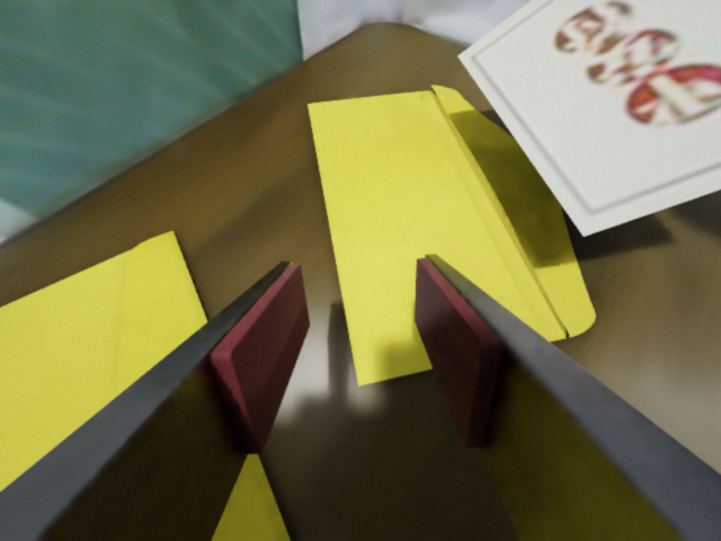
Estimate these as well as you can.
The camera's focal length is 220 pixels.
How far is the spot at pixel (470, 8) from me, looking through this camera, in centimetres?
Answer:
around 22.7 centimetres
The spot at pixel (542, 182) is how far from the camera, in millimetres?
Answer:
around 153 millimetres
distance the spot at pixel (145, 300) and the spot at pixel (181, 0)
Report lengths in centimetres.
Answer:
around 18.9 centimetres
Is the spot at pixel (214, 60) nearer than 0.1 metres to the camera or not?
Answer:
no
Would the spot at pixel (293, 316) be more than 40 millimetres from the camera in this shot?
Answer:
yes
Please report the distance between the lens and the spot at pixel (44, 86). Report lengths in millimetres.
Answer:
around 120 millimetres
